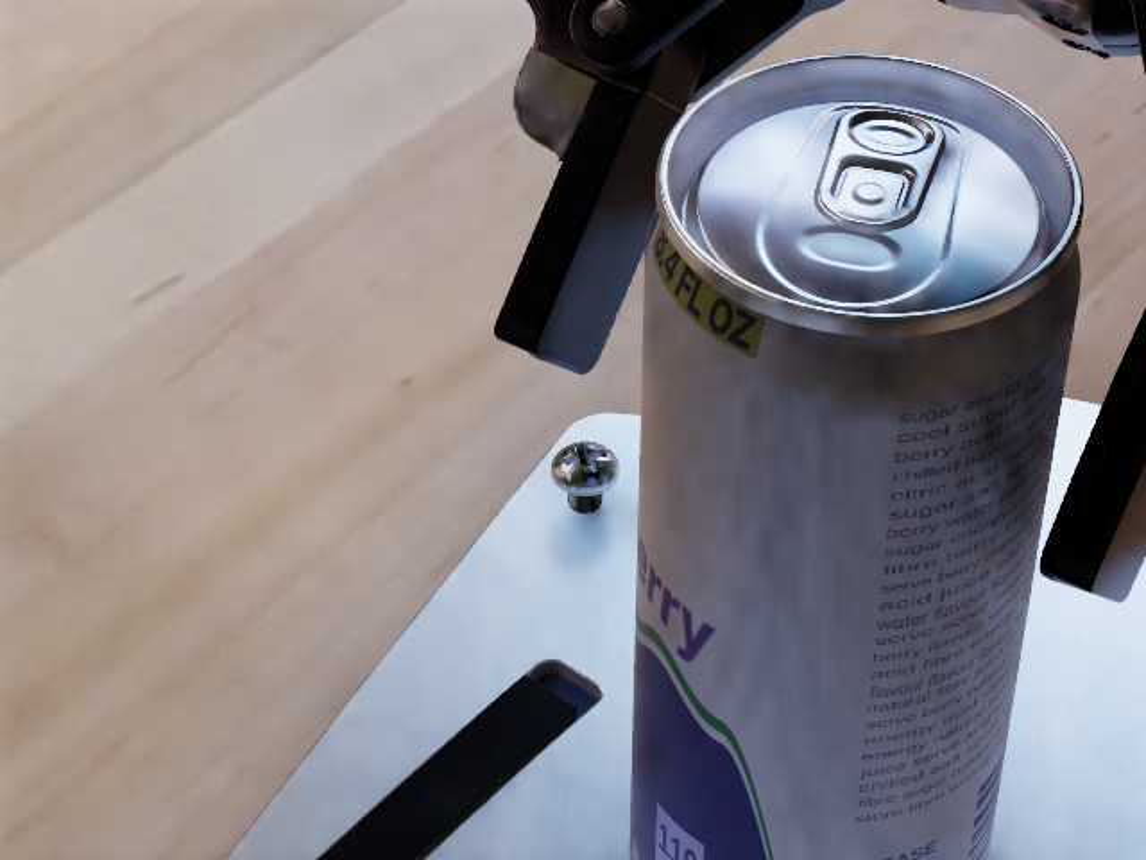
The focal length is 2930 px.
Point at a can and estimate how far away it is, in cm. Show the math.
Location: (765, 706)
Endpoints: (639, 453), (1050, 464)
Span in pixels = sqrt((1050 - 639)^2 + (464 - 453)^2) = 411 px
Physical span ≈ 5.1 cm
Distance from the camera = focal length * physical span / span in pixels = 2930 * 5.1 / 411 = 36.4 cm
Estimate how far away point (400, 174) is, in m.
0.60
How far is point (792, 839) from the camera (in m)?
0.39
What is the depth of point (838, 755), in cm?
38.0
